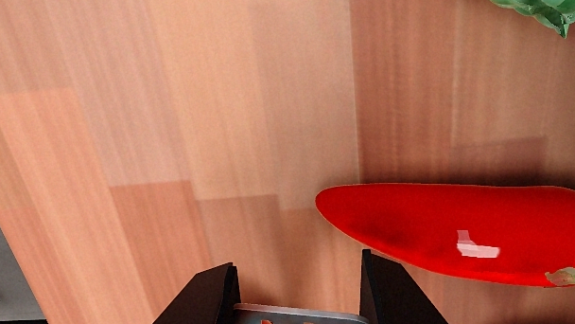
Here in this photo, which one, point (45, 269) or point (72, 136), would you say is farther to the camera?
point (45, 269)

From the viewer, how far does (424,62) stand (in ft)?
0.407

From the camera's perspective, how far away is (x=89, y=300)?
0.174 m

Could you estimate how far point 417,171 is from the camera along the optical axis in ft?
0.457

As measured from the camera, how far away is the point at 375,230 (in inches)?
5.05

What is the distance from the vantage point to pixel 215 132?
0.139 meters

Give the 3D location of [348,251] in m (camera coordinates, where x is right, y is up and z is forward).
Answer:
(0.023, -0.033, 0.155)

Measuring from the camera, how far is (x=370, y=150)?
137mm

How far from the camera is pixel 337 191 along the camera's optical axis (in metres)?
0.136

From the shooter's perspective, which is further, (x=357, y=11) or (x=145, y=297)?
(x=145, y=297)

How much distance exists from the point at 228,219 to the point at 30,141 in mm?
70

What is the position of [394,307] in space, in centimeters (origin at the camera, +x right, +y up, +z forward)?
(2.1, -2.9, 8.2)

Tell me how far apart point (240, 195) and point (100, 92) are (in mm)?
56

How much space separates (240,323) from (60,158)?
9.3cm

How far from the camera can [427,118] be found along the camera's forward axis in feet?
0.431

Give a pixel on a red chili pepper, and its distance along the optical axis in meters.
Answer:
[525,243], 0.115 meters

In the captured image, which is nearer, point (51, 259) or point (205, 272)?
point (205, 272)

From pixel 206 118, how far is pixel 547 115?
0.352 ft
